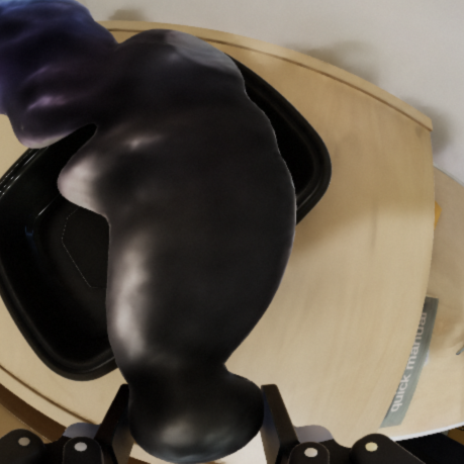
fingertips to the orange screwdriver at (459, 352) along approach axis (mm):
69
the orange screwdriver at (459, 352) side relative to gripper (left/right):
right
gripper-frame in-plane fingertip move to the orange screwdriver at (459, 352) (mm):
305 right, 75 down
